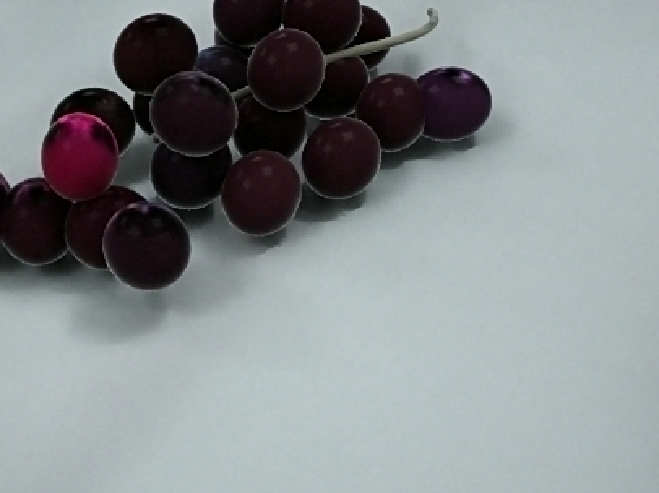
Can you tell me which is farther away, the surface at (557, 292) or the surface at (458, 49)?

The surface at (458, 49).

Report the depth value at the surface at (307, 219). Answer in cm. Roughly is fine.

32 centimeters.

What is the depth value of the surface at (333, 412) (cm)? Roughly is fine.

27 centimeters.

Could you estimate how far the dark red grapes located at (104, 219) is from the camera (cm)? Roughly is fine.

29 centimeters.

What's the camera's distance to the surface at (36, 174) (cm)? Roughly is fine.

34 centimeters.

what is distance of the surface at (492, 257) to the camera
Answer in cm. Roughly is fine.

31 centimeters.

What's the camera depth reading for the surface at (239, 380) (cm)? Roughly is fine.

27 centimeters.

